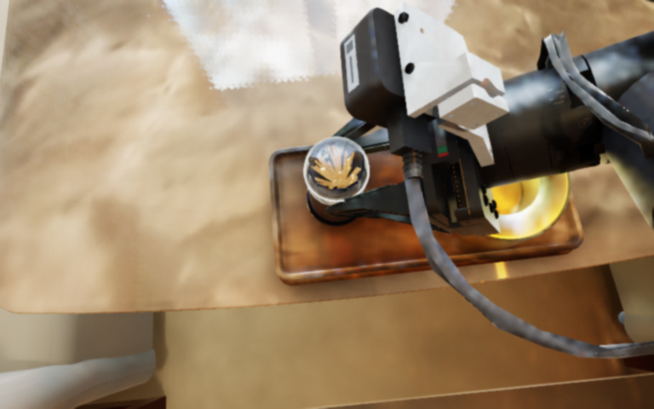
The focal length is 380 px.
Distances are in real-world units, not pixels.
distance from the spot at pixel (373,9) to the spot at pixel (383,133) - 5 inches.
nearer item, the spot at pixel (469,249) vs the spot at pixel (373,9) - The spot at pixel (373,9).
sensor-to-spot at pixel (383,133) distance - 11 inches.
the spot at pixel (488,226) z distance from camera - 8 inches.
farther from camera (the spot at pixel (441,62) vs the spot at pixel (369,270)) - The spot at pixel (369,270).
